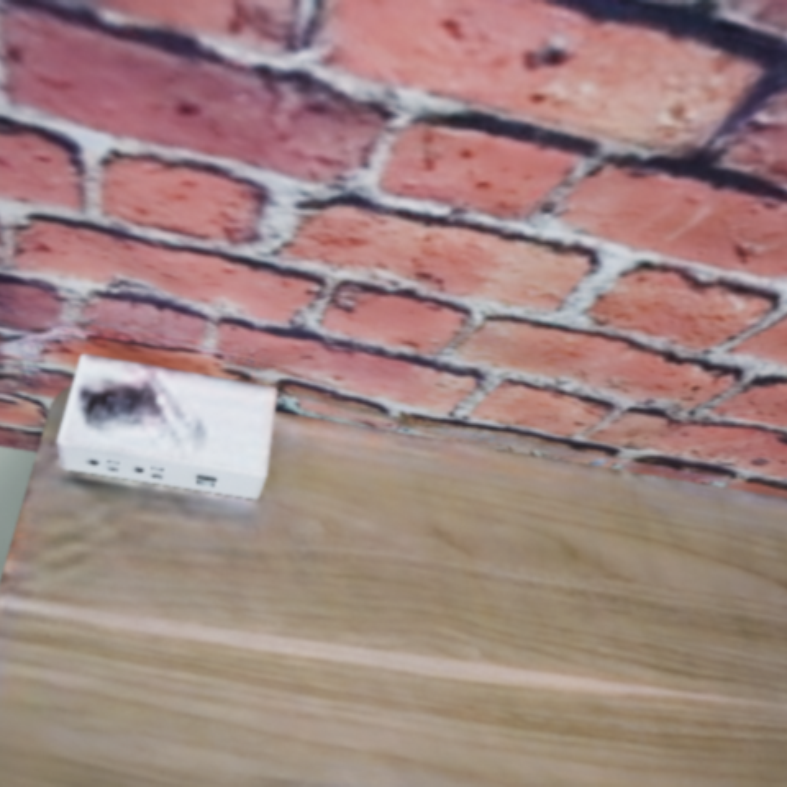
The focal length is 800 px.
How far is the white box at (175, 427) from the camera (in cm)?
53.1
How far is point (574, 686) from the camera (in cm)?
55.9
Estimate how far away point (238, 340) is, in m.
0.57
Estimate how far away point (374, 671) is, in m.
0.54
